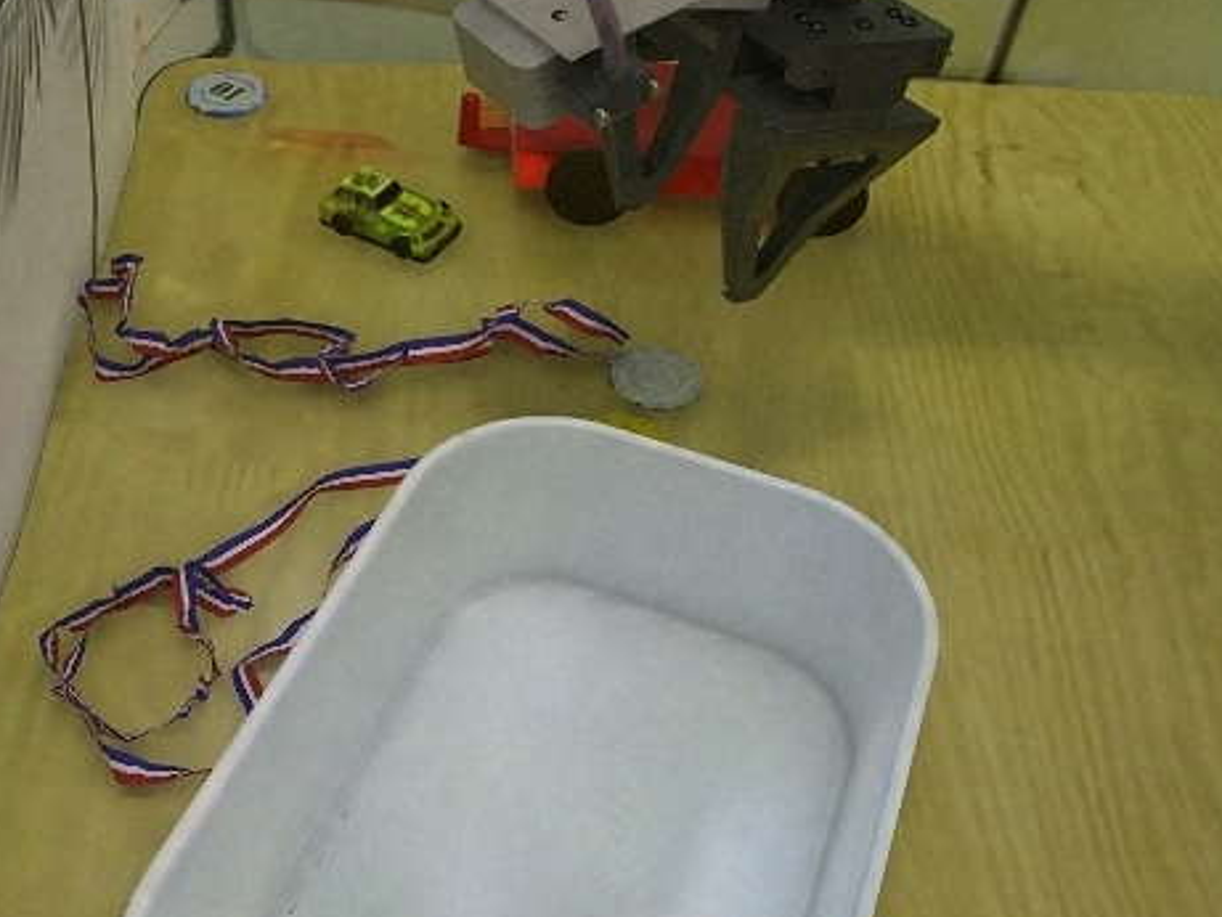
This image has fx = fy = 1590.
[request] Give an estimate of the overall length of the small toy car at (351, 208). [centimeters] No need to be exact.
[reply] 6
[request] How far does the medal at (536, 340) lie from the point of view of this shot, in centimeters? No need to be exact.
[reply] 62
